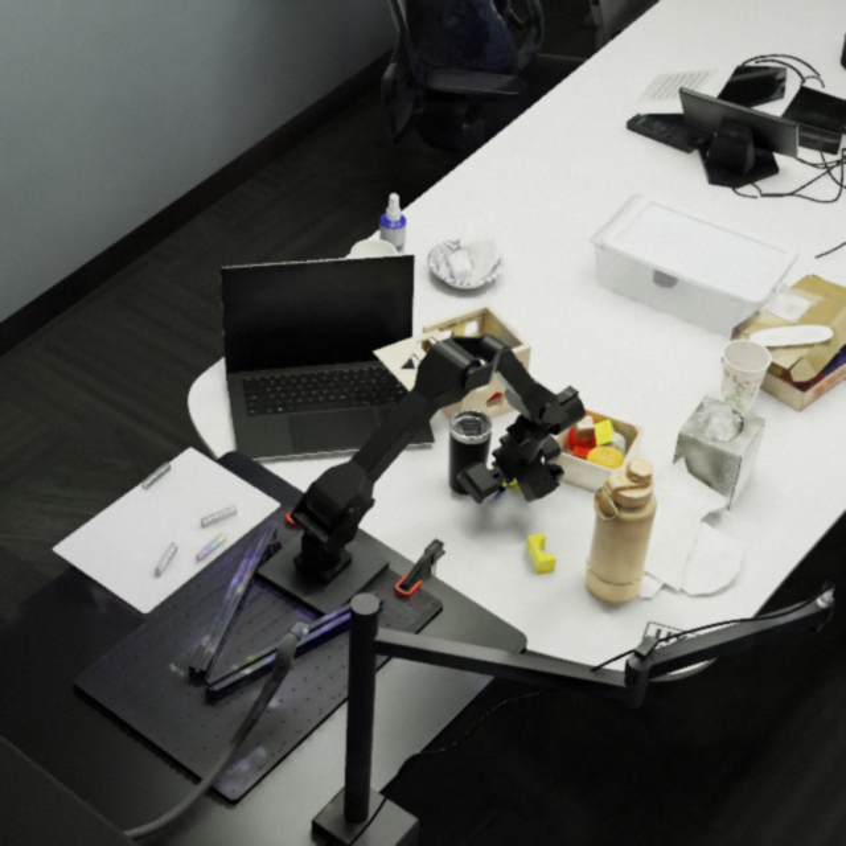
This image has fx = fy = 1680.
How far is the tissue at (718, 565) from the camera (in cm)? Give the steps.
Real size ≈ 8.2 cm
Edge pixels: (688, 554), (736, 572)
Apparent size = √((736 − 688)² + (572 − 554)²) = 51 px
Distance from the camera = focal length × real size ÷ apparent size = 1680 × 8.2 ÷ 51 = 270.1 cm
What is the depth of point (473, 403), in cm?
294.0
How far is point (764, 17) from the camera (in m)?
4.141
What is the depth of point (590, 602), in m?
2.684
